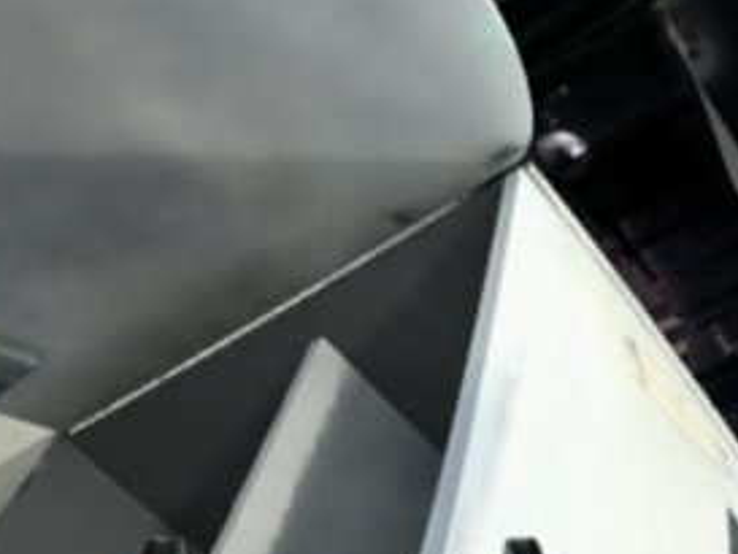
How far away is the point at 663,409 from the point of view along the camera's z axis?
36.6 centimetres

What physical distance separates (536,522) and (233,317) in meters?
0.27

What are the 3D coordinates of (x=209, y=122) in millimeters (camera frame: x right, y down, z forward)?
(-69, -66, 321)

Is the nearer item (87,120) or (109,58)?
(109,58)

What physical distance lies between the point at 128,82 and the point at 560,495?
0.23m

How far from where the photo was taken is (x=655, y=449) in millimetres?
336

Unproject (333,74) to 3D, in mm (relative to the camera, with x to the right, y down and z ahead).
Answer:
(-14, -83, 304)

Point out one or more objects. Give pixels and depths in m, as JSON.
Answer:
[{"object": "white panel", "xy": [233, 25], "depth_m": 0.277}]

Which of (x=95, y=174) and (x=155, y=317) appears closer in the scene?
(x=95, y=174)

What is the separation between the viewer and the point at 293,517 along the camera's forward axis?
378mm

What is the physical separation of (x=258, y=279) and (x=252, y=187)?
83 mm

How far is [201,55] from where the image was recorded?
288mm

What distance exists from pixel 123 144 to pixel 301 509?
203 millimetres

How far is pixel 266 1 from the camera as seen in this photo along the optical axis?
269 millimetres

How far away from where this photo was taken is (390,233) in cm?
40.4

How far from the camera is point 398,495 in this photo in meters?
0.45

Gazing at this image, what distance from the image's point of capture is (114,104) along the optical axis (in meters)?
0.30
